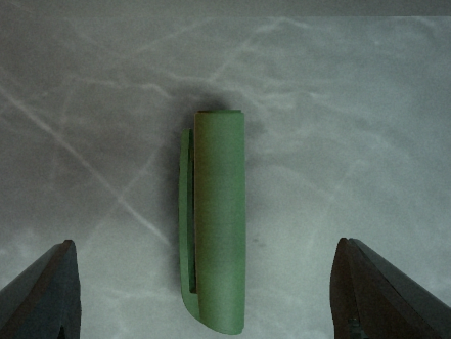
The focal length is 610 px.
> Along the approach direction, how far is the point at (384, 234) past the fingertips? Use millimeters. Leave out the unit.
48
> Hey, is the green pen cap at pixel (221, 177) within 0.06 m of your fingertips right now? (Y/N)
Y
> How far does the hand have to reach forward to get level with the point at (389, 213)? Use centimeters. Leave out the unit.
5.0
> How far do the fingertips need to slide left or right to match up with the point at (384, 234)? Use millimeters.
right by 51
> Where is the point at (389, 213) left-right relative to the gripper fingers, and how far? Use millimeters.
right by 52
